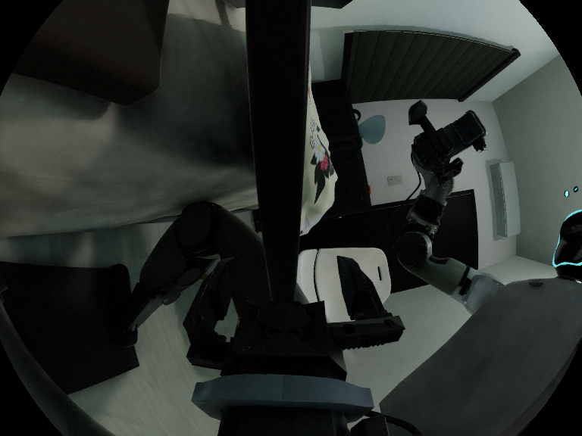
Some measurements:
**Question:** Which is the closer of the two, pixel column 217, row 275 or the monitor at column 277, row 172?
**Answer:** The monitor at column 277, row 172

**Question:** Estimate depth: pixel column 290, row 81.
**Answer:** About 6.5cm

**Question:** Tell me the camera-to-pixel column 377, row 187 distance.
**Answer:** About 185.6cm

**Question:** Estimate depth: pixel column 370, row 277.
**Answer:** About 95.6cm

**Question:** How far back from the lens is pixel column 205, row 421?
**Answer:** About 51.6cm

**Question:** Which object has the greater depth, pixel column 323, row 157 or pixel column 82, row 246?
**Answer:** Pixel column 323, row 157

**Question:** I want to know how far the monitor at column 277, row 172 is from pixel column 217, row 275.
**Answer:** About 7.8cm

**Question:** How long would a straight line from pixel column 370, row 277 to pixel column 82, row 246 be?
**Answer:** About 107.3cm

